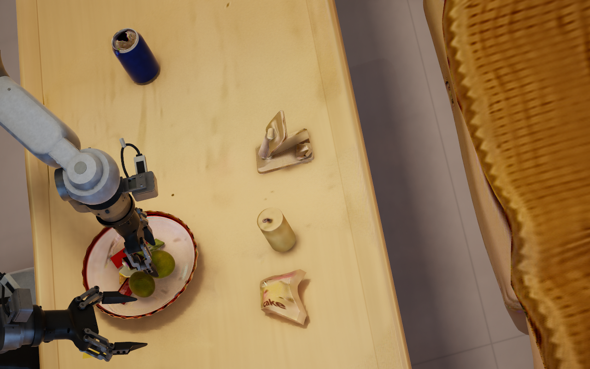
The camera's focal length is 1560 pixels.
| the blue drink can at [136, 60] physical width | 0.2 feet. |
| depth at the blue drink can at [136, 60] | 10.3 feet. |
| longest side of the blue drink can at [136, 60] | 0.4 feet. |
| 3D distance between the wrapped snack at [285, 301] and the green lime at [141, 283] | 0.9 feet. |
